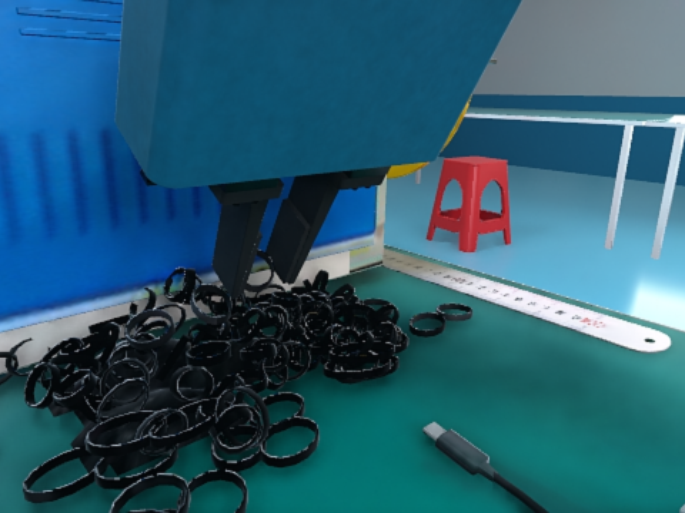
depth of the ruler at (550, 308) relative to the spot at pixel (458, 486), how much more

159 mm.

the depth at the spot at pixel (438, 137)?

241 mm.

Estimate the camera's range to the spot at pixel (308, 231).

258 mm.

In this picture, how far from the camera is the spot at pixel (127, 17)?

163 mm.

